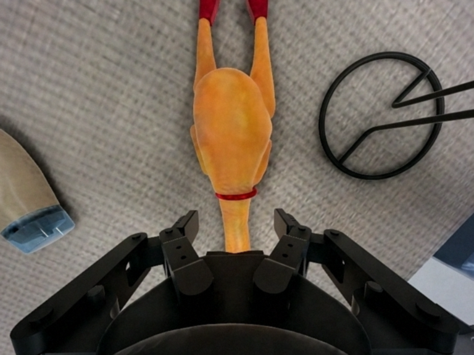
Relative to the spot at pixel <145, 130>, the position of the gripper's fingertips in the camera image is lower.
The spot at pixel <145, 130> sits 0.137 m from the gripper's fingertips.
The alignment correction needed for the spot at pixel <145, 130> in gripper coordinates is 0.100 m to the left and 0.088 m up.
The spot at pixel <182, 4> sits 0.214 m from the gripper's fingertips.
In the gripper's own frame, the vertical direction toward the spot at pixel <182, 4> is up.
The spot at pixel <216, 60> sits 0.160 m from the gripper's fingertips.
